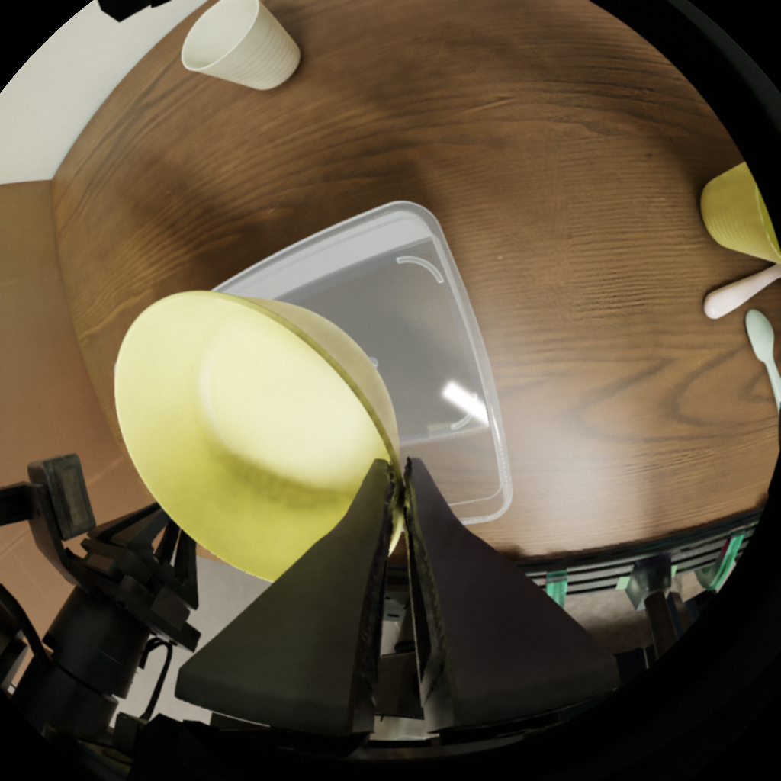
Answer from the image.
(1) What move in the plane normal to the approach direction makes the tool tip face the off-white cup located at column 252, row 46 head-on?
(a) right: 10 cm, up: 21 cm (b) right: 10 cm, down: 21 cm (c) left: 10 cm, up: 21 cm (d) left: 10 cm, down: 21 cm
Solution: (c) left: 10 cm, up: 21 cm
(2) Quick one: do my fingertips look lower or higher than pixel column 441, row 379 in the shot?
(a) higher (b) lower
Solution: (b) lower
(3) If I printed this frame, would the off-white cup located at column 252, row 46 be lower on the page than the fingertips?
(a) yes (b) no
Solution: (b) no
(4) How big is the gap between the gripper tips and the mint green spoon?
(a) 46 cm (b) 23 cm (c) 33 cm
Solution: (c) 33 cm
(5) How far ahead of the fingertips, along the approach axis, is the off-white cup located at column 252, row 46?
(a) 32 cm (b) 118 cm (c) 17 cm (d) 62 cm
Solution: (c) 17 cm
